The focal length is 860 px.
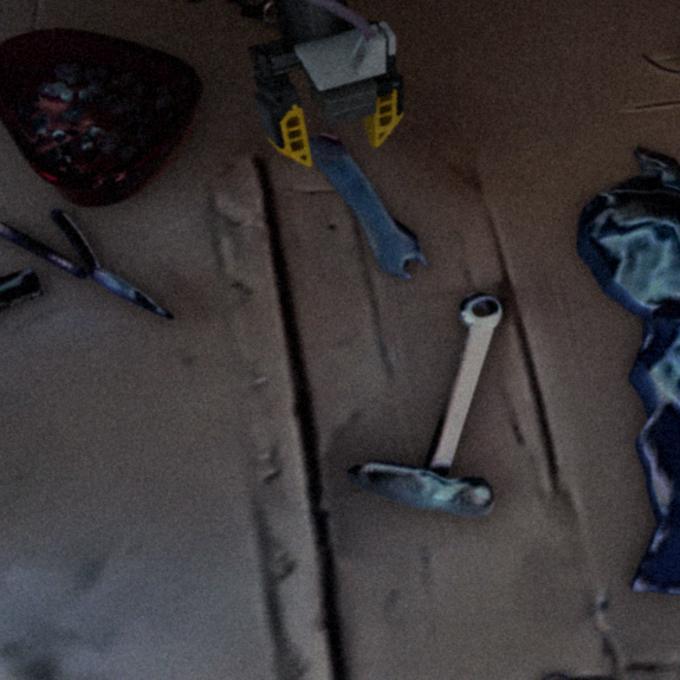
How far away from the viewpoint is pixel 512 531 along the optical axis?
0.627 m

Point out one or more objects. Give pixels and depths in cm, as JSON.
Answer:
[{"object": "red parts tray", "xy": [75, 68], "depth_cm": 81.4}, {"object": "blue spanner", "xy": [397, 251], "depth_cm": 73.6}, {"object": "hammer", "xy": [440, 491], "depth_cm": 61.4}]

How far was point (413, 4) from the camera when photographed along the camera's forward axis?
0.886 meters

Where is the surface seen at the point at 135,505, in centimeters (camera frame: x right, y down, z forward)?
(-14.8, 12.0, 64.3)

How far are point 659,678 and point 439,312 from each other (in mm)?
313

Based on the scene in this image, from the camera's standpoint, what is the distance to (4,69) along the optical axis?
800 mm

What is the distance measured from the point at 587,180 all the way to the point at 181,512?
456 millimetres

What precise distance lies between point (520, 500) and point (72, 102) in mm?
538

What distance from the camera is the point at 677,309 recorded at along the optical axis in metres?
0.688

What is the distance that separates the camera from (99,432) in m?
0.671

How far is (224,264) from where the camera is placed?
29.11 inches

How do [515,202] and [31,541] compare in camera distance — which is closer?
[31,541]

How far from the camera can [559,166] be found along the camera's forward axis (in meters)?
0.783

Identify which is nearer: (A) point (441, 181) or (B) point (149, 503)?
(B) point (149, 503)

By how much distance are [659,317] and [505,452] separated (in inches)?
6.76

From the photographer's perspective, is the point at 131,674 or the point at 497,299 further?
the point at 497,299

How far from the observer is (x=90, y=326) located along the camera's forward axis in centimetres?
71.3

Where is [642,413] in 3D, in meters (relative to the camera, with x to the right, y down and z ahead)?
(0.237, 0.057, 0.667)
